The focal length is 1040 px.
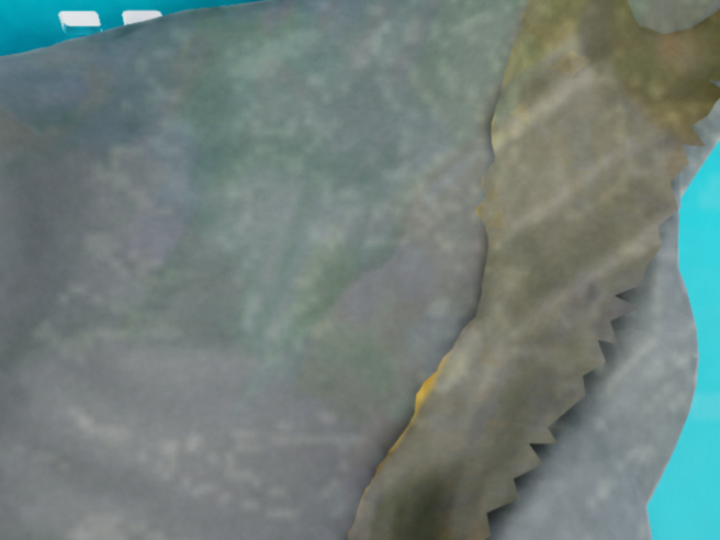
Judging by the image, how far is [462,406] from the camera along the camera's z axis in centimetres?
13.7

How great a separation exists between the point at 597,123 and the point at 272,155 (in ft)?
0.159

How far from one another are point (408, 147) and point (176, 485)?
0.061 meters

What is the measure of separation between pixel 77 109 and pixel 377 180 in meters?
0.048

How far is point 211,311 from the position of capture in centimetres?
14.6

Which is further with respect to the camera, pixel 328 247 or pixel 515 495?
pixel 328 247

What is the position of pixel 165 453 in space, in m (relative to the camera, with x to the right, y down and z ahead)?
(-0.026, 0.024, 0.134)

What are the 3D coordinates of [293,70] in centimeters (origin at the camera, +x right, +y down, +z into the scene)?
(-1.1, -3.2, 17.1)

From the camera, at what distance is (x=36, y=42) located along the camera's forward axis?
212mm

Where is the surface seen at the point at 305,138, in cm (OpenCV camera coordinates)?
(-0.8, -2.0, 16.2)

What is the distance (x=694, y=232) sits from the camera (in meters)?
0.249

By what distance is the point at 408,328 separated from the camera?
14.4 cm

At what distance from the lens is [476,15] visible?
6.54 inches

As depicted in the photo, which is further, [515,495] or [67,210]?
[67,210]

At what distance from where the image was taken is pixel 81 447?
0.133 m

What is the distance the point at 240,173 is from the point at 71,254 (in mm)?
29

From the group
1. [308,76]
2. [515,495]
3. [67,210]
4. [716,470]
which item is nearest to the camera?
[515,495]

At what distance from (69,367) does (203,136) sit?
0.046 meters

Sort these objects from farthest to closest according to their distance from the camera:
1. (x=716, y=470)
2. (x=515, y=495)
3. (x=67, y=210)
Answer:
(x=716, y=470)
(x=67, y=210)
(x=515, y=495)

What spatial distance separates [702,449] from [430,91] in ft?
0.396

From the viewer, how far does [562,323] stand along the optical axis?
13.9 centimetres

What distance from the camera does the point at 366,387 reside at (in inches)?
5.53
